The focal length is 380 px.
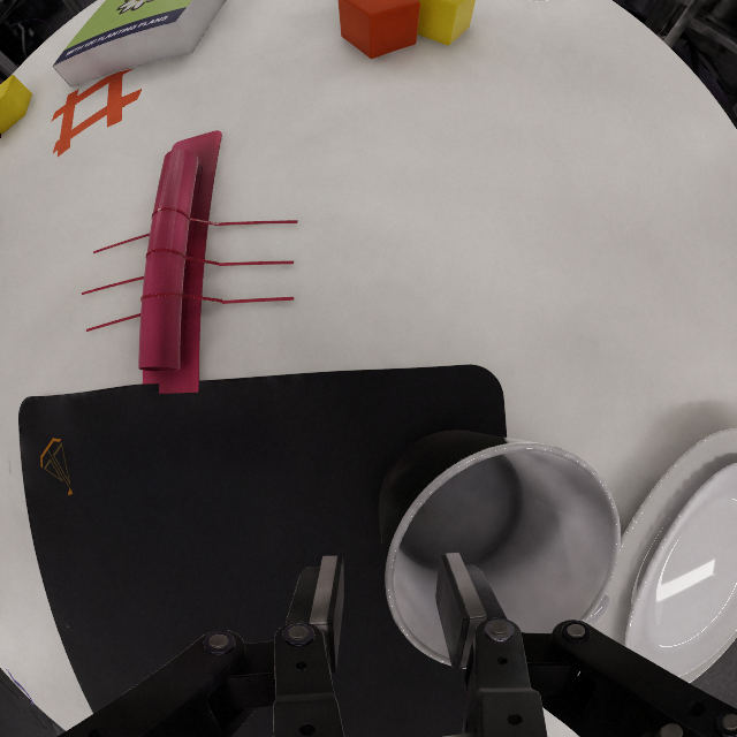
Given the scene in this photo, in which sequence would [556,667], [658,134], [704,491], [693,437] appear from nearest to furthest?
[556,667]
[704,491]
[693,437]
[658,134]

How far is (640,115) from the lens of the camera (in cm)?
24.3

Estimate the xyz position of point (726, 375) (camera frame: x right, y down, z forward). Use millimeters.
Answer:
(297, 6, 216)

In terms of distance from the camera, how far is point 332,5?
25.9 cm

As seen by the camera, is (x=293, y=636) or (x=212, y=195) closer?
(x=293, y=636)

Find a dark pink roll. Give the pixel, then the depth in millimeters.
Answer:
(176, 324), 207 millimeters

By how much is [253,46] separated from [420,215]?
24.7 cm

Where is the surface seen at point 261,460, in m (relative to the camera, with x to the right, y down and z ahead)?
(-0.063, 0.054, 0.213)

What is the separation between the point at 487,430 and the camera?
0.700 feet

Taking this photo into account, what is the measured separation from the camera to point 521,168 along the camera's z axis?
234 mm

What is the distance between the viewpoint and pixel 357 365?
221 millimetres

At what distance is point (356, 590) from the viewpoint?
204 millimetres

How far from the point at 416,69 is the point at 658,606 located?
0.46 m

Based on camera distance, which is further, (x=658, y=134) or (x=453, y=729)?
(x=658, y=134)

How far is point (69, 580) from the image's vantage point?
203mm

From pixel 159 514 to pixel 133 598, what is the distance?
0.08 meters

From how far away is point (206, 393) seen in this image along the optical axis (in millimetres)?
218

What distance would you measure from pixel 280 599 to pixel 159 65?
481mm
